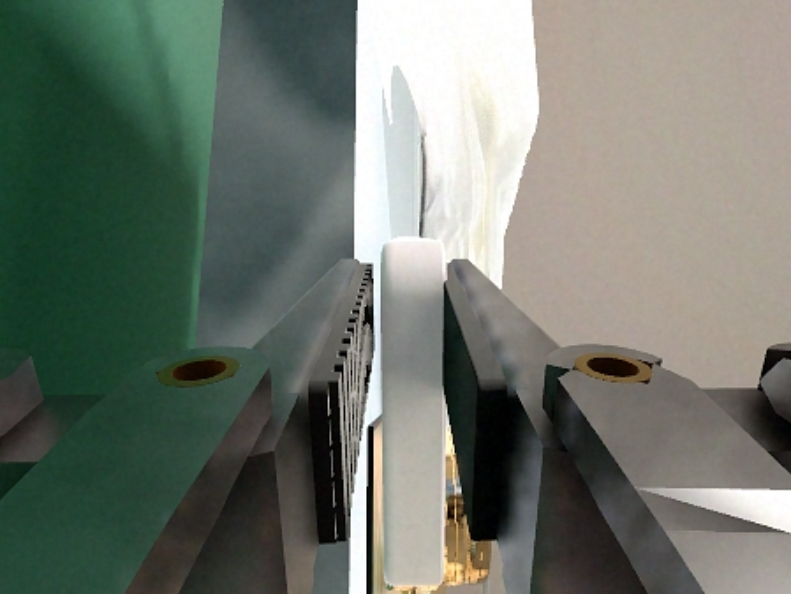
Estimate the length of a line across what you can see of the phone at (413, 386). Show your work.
Physical size ≈ 7.2 cm
Edges: (413, 238), (413, 586)
Size in pixels = 586 - 238 = 348 px
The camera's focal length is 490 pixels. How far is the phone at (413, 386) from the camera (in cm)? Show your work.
Distance from the camera = focal length * physical size / size in pixels = 490 * 7.2 / 348 = 10.1 cm
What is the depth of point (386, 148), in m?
0.262
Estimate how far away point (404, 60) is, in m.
0.156
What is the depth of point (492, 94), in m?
0.207
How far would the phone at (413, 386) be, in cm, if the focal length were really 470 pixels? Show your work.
Distance from the camera = focal length * physical size / size in pixels = 470 * 7.2 / 348 = 9.7 cm
